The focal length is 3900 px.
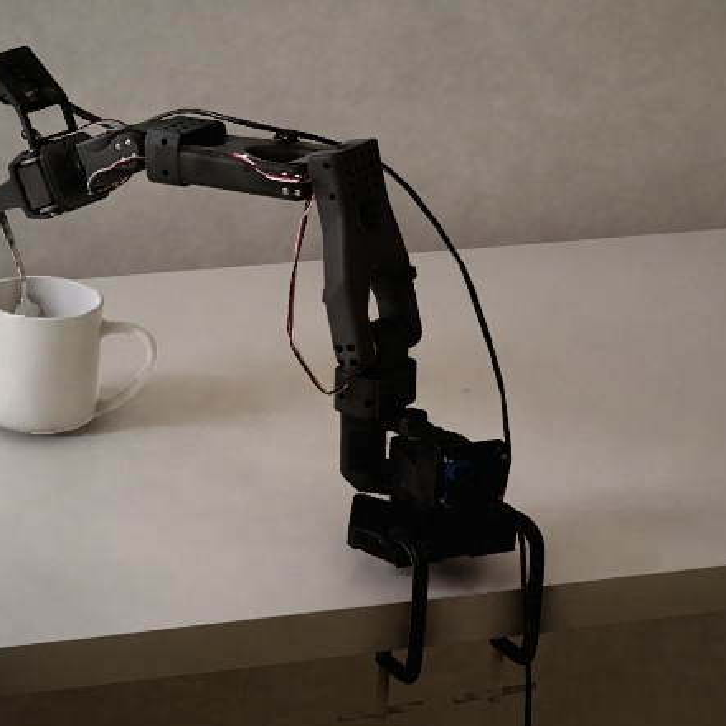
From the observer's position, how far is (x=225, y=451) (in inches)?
105.47

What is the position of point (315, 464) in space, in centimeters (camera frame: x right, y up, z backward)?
(-3.2, -6.9, -266.8)

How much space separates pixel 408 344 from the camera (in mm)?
2525

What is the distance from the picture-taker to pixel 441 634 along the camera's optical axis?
2.490 meters

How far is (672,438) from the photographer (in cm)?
275.6

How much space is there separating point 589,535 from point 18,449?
395 mm

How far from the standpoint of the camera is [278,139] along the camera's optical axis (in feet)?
8.383

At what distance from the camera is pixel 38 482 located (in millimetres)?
2607

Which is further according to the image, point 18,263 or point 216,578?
point 18,263

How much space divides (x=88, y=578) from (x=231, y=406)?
1.031ft

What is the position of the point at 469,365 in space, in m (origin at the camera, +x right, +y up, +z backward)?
(0.078, -0.002, -2.861)

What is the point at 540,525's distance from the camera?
2597mm

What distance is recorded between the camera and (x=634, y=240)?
314.4 centimetres

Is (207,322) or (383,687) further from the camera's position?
(207,322)

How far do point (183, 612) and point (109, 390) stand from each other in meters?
0.369

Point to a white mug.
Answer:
(40, 380)

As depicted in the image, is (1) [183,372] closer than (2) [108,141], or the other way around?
(2) [108,141]

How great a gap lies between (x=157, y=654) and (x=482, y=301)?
25.83 inches
